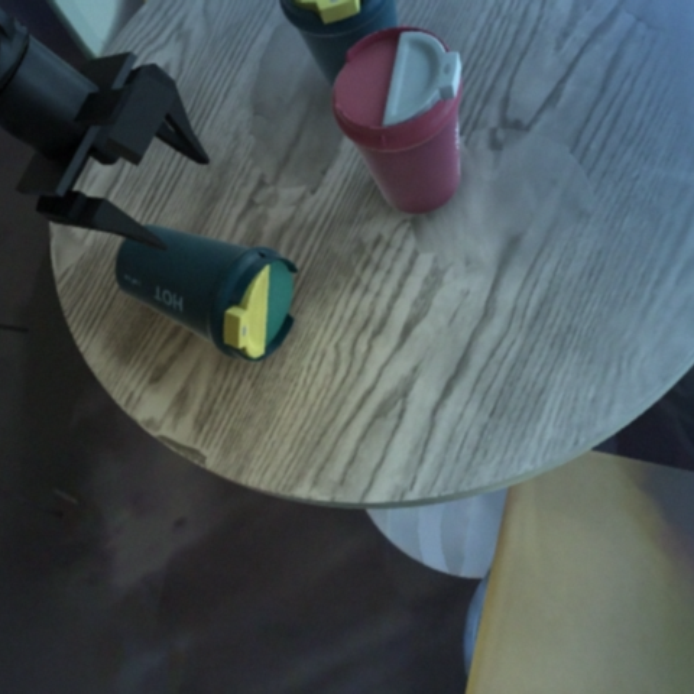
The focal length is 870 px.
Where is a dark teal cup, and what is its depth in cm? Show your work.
Pixel: (182, 279)
Endpoints: (159, 313), (191, 232)
Size in the image = sqrt((191 - 159)^2 + (313 - 232)^2) = 87 px
True size: about 6.8 cm
Distance = focal length * true size / size in the image = 870 * 6.8 / 87 = 68.0 cm
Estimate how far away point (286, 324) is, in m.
0.680
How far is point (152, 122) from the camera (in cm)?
48.4
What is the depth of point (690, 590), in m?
0.806
